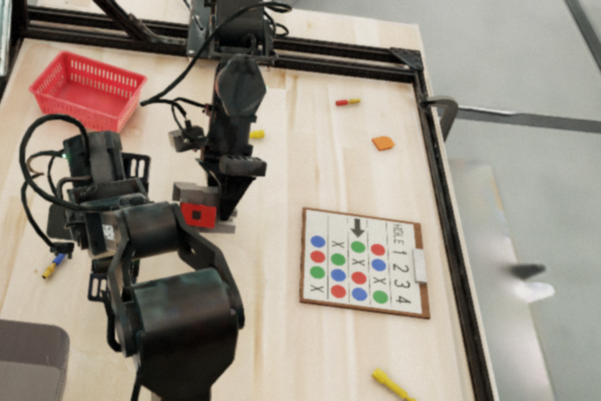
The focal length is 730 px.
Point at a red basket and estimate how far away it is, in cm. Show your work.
Pixel: (86, 109)
Edges: (38, 76), (135, 108)
Size in the image = √((135 - 38)² + (108 - 76)²) = 102 px
True size ≈ 15.7 cm
Depth = focal length × true size / size in the image = 730 × 15.7 / 102 = 112.4 cm
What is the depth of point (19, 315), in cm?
93.6
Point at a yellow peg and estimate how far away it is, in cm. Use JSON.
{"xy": [383, 377], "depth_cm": 93.6}
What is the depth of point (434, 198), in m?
1.179
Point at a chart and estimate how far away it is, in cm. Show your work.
Pixel: (345, 247)
Edges: (300, 254), (425, 271)
Size in the image = √((425 - 300)² + (271 - 254)²) = 126 px
True size ≈ 18.3 cm
Depth = focal length × true size / size in the image = 730 × 18.3 / 126 = 106.0 cm
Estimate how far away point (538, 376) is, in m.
1.969
